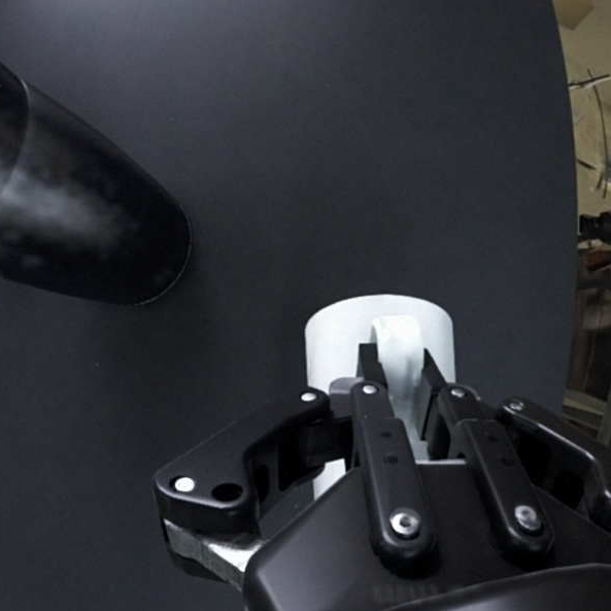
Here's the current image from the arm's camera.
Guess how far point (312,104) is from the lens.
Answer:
31.8 cm
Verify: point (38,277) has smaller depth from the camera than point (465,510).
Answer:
No
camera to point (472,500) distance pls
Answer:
8.0 cm
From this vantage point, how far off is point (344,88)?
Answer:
31.9 cm
